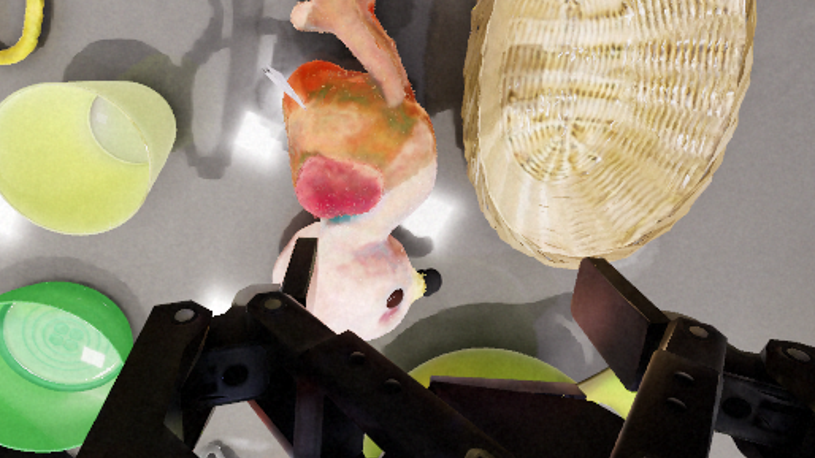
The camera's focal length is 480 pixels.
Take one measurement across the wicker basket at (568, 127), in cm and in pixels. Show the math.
Actual span ≈ 16.5 cm
Edge pixels: (467, 44), (749, 83)
Span in the image = sqrt((749 - 467)^2 + (83 - 44)^2) = 285 px
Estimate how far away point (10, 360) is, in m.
0.356
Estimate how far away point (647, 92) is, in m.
0.314
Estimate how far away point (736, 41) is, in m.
0.271
